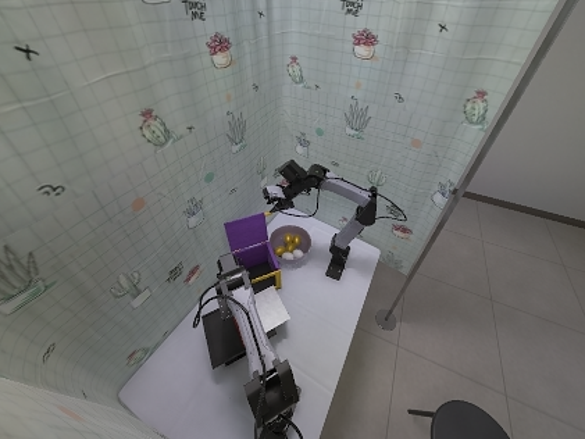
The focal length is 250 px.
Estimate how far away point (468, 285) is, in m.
1.919
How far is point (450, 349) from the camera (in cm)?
158.1
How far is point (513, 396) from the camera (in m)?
1.406
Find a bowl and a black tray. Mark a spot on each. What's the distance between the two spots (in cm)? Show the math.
Bowl: at (278, 241), depth: about 128.6 cm
Black tray: at (221, 338), depth: about 85.0 cm
Gap in the image plane: about 28.6 cm
Depth gap = 128.6 - 85.0 = 43.6 cm
Total distance = sqrt(gap in the image plane^2 + depth gap^2) = sqrt(28.6^2 + 43.6^2) = 52.1 cm
